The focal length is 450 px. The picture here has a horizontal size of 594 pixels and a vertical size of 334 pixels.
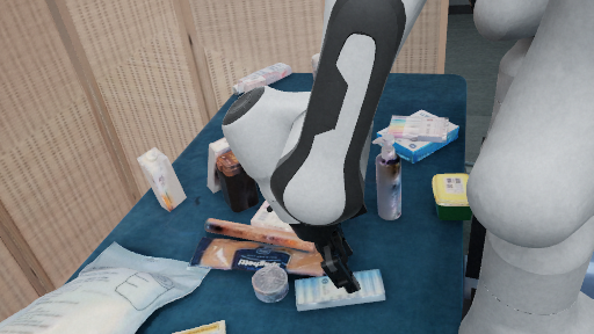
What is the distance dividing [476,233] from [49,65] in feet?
4.704

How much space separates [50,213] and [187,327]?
1.155 metres

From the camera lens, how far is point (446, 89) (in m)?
1.316

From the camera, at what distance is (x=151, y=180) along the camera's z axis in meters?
0.957

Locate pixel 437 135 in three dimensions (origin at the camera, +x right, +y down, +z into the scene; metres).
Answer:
(0.321, -0.073, 1.032)

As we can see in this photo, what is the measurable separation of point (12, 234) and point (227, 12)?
1182 mm

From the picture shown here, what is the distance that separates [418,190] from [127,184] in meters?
1.370

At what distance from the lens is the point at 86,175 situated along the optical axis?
1740mm

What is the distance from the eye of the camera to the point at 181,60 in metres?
2.011

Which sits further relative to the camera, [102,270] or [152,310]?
[102,270]

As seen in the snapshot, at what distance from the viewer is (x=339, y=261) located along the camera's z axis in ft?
2.064

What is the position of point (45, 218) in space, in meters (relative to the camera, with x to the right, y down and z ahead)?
(-0.903, 0.186, 1.630)

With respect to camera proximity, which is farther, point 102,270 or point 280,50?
point 280,50

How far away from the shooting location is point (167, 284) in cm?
78.2

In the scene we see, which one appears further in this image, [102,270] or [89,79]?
[89,79]

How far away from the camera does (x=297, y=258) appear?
2.648 feet

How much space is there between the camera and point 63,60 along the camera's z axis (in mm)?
1571
